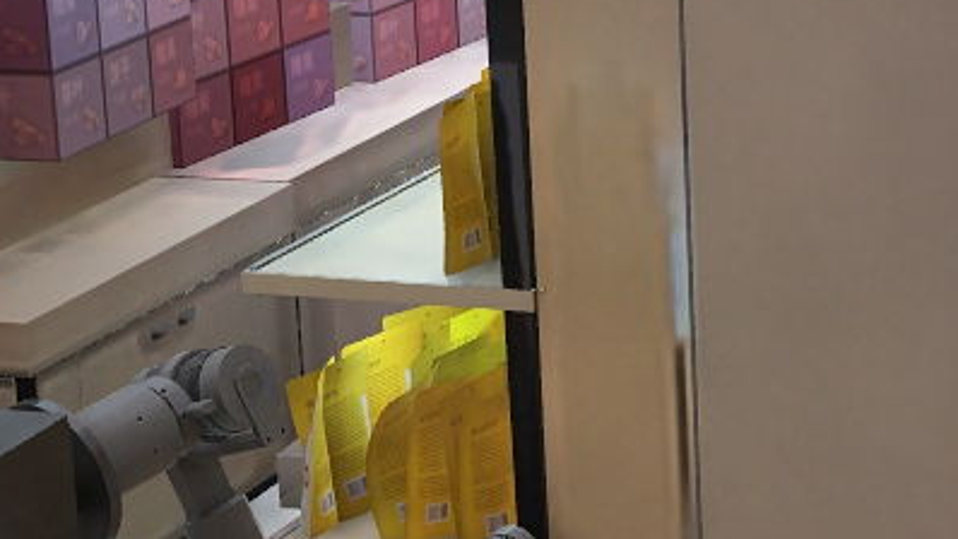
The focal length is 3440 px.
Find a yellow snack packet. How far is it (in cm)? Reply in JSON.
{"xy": [468, 188], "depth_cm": 386.6}
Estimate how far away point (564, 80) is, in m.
3.716
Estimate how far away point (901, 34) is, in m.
3.554
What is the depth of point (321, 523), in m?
4.025
